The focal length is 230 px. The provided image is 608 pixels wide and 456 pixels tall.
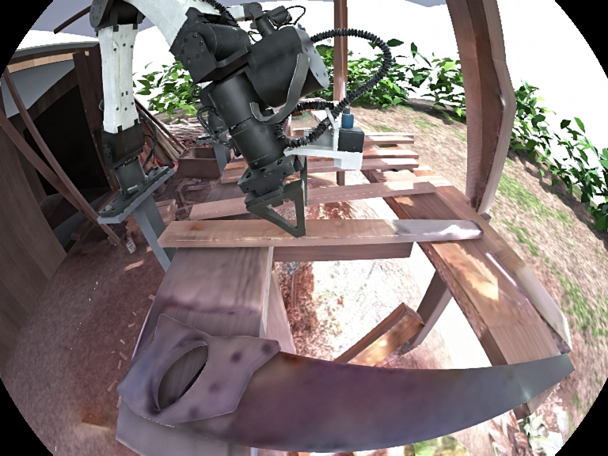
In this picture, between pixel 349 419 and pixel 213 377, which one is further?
pixel 213 377

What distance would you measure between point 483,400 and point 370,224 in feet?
0.89

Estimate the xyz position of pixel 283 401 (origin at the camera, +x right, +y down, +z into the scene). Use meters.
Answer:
(-0.017, 0.145, 0.157)

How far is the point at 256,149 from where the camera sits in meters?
0.24

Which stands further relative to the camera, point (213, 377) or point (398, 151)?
point (398, 151)

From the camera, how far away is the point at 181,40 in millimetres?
169

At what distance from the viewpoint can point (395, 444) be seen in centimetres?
11.6

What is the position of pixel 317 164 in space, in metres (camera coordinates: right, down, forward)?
(0.032, -0.146, 0.520)

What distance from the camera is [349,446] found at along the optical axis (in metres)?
0.12

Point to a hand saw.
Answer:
(275,385)

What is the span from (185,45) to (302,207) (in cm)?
22.3

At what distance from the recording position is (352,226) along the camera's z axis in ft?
1.09

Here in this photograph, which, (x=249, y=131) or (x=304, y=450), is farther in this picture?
(x=249, y=131)

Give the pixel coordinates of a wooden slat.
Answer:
(360, 189)

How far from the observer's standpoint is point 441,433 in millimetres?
114

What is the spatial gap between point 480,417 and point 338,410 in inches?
5.28

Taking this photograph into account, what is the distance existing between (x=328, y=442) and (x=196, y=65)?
358 millimetres

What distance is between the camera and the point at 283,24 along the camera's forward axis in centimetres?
57.3

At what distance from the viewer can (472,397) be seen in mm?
133
